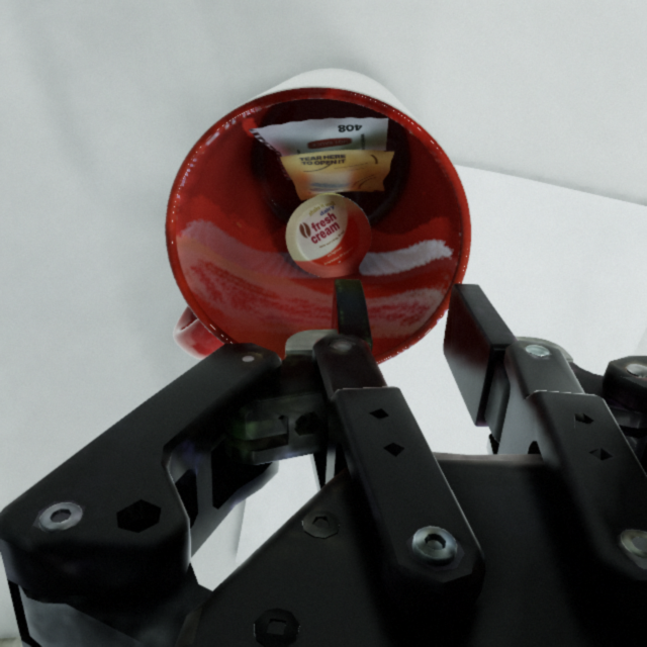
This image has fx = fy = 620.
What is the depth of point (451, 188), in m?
0.173
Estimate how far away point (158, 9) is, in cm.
25.2
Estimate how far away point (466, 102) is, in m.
0.265
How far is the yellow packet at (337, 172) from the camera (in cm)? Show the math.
Physical size ≈ 3.8 cm
Edge pixels: (290, 177), (390, 168)
Size in pixels = √((390 - 290)² + (177 - 168)²) = 100 px
Depth = focal length · physical size / size in pixels = 620 · 3.8 / 100 = 23.6 cm
